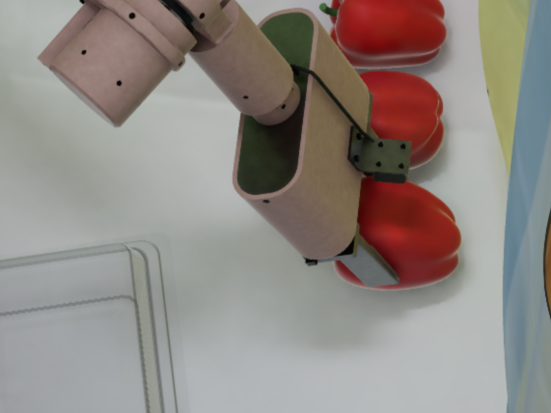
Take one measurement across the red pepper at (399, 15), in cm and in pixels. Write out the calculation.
Physical size ~ 9.1 cm
Endpoints: (329, 15), (444, 15)
Size in pixels = 444 - 329 = 115 px
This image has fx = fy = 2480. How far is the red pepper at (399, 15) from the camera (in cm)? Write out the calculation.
Depth = focal length * physical size / size in pixels = 2480 * 9.1 / 115 = 196.2 cm
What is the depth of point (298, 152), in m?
1.672
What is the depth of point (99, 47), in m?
1.558
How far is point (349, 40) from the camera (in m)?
1.906
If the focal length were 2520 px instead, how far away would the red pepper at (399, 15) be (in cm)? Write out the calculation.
Depth = focal length * physical size / size in pixels = 2520 * 9.1 / 115 = 199.4 cm
